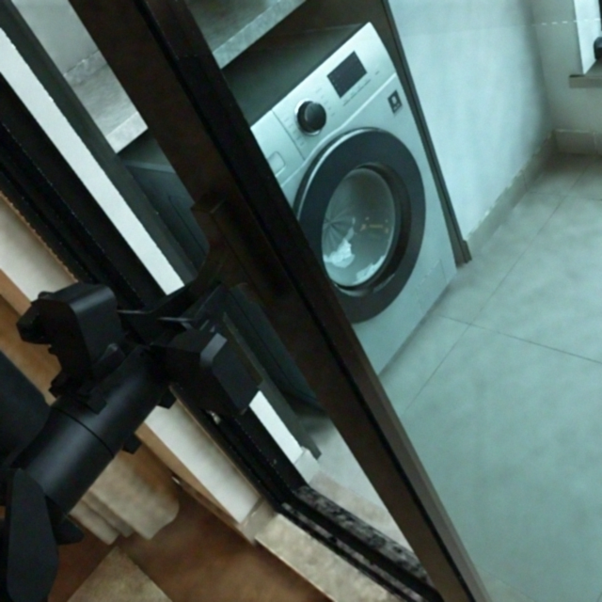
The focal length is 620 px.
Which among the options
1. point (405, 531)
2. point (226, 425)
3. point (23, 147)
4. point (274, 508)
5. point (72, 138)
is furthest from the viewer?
point (274, 508)

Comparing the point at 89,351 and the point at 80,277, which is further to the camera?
the point at 80,277

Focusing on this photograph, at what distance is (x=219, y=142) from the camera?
1.435ft

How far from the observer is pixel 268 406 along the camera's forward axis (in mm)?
1484

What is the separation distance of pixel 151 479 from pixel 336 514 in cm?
48.9

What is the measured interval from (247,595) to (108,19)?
139.6 cm

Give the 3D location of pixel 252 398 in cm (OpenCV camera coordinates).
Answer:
(-3.3, 6.6, 42.5)

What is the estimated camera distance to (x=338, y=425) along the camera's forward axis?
0.721 meters

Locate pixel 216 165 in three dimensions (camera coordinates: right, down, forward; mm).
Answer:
(-61, -99, 454)

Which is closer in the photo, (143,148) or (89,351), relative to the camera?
(89,351)

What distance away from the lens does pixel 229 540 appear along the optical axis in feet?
5.305

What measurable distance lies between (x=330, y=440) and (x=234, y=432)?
0.389 m

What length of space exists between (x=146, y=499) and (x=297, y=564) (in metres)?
0.430

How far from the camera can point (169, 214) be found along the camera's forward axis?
1478mm

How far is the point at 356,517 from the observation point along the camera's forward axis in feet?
4.928

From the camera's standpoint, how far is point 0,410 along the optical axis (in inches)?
14.02

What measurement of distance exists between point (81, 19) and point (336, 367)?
355 millimetres

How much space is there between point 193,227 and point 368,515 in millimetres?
803

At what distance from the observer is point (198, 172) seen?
484 millimetres

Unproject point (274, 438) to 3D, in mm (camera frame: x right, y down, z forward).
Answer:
(-64, 328, 1482)

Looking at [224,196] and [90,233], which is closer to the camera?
[224,196]

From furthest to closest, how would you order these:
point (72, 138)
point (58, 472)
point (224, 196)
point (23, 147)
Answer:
point (72, 138) → point (23, 147) → point (224, 196) → point (58, 472)

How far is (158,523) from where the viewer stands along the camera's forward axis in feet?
5.426
